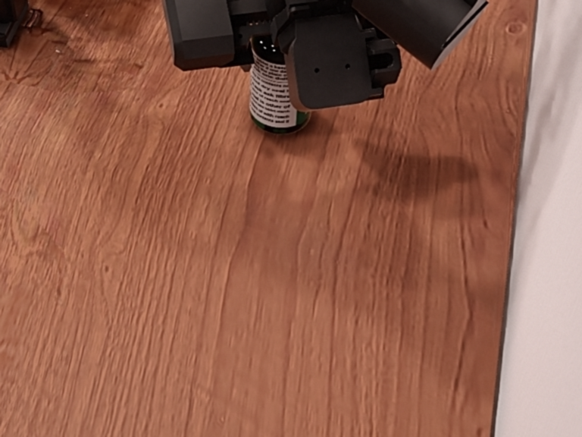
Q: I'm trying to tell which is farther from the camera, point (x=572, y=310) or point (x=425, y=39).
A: point (x=425, y=39)
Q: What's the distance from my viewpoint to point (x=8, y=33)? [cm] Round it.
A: ~91 cm
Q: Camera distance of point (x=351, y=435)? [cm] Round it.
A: ~68 cm
